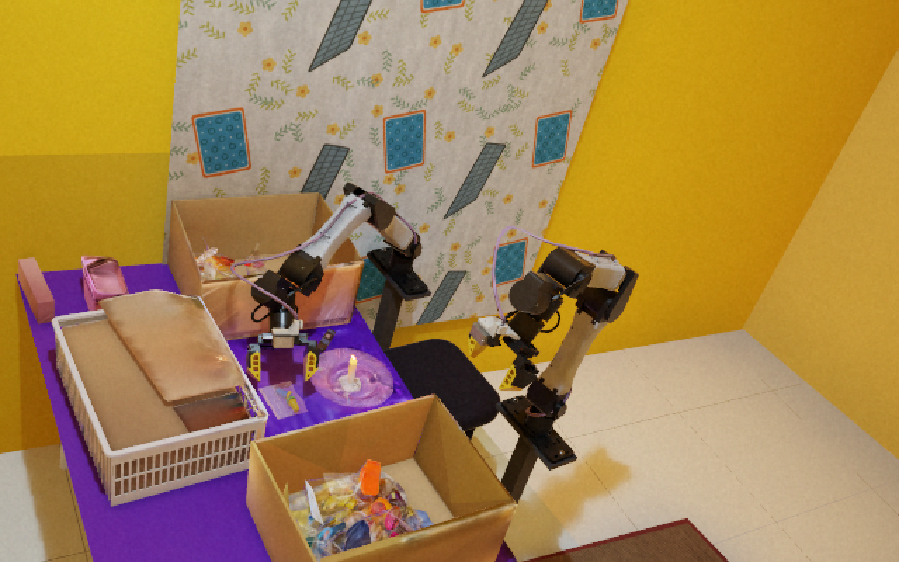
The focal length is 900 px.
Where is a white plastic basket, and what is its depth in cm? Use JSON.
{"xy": [141, 378], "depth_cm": 174.7}
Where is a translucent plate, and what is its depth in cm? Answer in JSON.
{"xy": [339, 361], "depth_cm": 208.5}
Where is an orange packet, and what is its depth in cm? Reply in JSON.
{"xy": [365, 481], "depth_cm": 172.9}
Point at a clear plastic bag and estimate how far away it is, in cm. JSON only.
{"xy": [285, 405], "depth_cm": 192.6}
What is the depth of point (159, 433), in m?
1.649
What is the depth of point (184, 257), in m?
2.081
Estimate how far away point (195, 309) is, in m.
1.916
